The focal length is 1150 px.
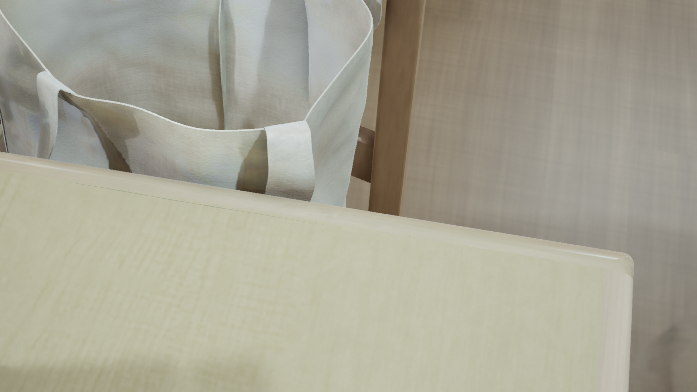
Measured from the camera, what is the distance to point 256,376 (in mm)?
689

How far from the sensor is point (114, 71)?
105.3cm

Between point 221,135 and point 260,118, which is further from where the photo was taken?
point 260,118

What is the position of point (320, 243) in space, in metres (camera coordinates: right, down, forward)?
(-0.018, 0.031, 0.751)

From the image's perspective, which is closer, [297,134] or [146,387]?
[146,387]

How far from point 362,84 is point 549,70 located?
1.112m

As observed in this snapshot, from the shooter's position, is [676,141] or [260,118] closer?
[260,118]

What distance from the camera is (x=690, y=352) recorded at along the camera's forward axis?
159.4 cm

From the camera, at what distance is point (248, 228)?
0.757 m

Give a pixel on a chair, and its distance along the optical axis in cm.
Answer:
[386,142], 105.5 cm

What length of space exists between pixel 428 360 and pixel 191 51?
1.475ft

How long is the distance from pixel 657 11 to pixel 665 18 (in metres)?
0.021

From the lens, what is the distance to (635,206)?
68.91 inches

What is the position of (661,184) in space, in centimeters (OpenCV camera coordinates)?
(48.2, -1.8, 177.8)

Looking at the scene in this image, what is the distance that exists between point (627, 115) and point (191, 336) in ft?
4.267

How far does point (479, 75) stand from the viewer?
1.913 meters

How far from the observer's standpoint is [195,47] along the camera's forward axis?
40.58 inches

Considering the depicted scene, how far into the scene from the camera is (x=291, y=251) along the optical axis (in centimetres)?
74.7
